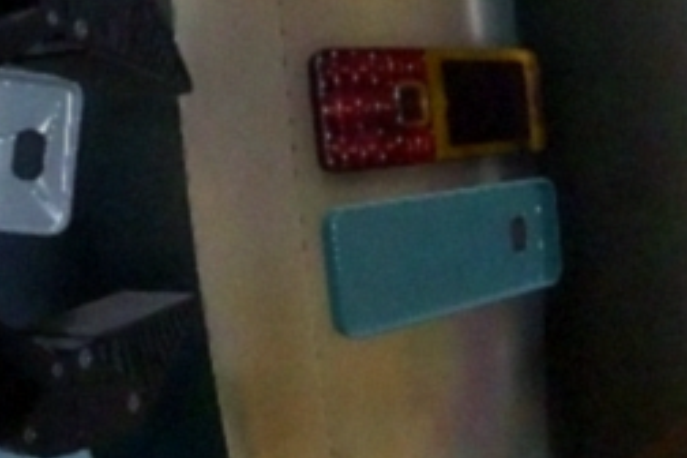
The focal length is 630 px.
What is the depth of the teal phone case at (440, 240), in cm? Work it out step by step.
Physical size ≈ 6.1 cm
Edges: (434, 193), (451, 315)
Apparent size = √((451 - 434)² + (315 - 193)²) = 123 px
Distance = focal length · physical size / apparent size = 630 · 6.1 / 123 = 31.2 cm
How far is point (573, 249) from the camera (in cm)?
36.5
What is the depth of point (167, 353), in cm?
17.3
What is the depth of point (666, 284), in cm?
41.8
